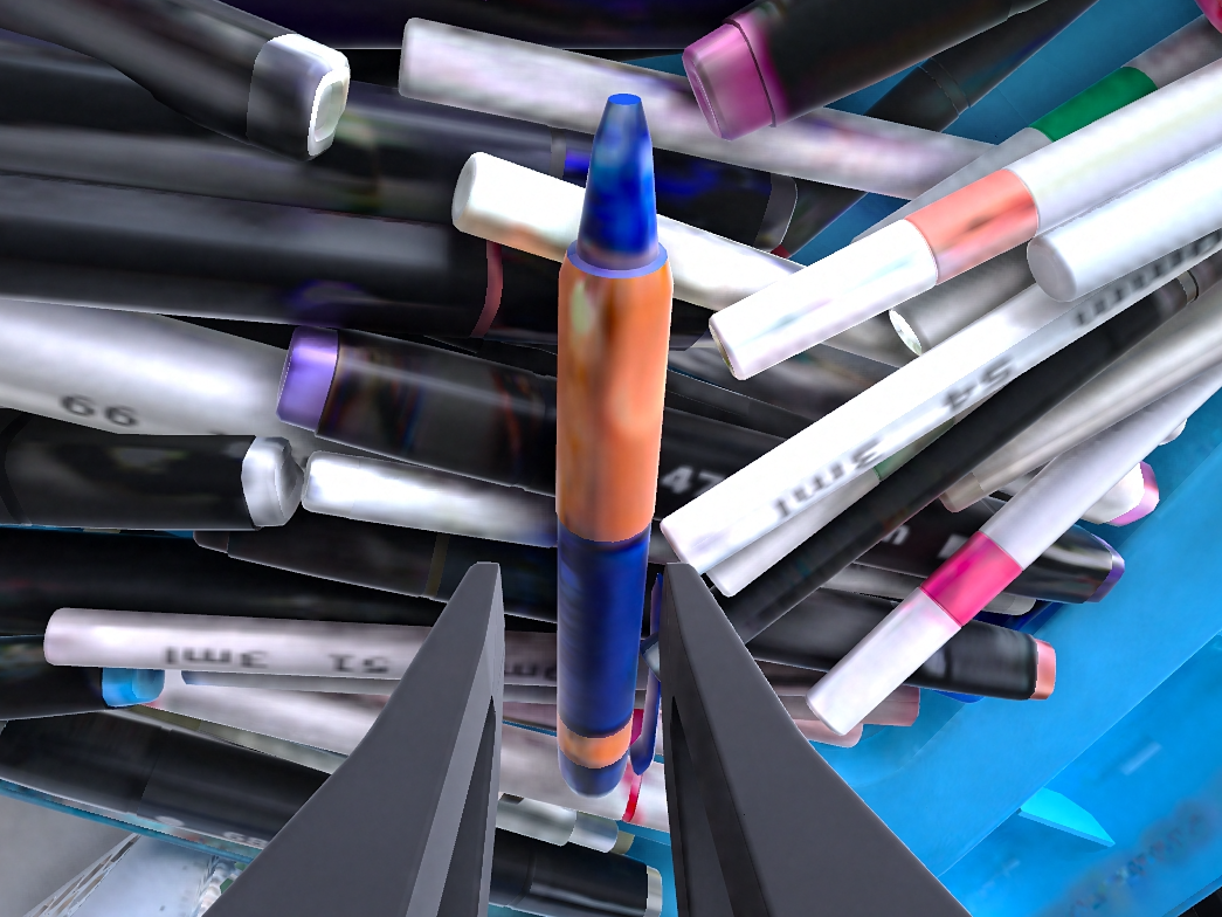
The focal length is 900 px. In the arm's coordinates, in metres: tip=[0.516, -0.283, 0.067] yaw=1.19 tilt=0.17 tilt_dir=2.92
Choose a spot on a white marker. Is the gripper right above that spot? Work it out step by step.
White marker: pixel (1027, 324)
Where the gripper would land: (583, 548)
Gap right in the picture ≈ 0.056 m
Gap up in the picture ≈ 0.027 m
Picture right, in the arm's axes = (cos(yaw), sin(yaw)) = (cos(1.19), sin(1.19)) = (0.372, 0.928)
Picture up, in the arm's axes = (-sin(yaw), cos(yaw)) = (-0.928, 0.372)
Move = gap right · picture right + gap up · picture up = 0.056 · (0.372, 0.928) + 0.027 · (-0.928, 0.372) = (-0.004, 0.062) m
Goal = tip + move = (0.516, -0.283) + (-0.004, 0.062) = (0.512, -0.221) m
Length of the move = √((-0.004)² + 0.062²) = 0.062 m
Lined up (within 0.02 m)? 0.062 ≥ 0.02, so no
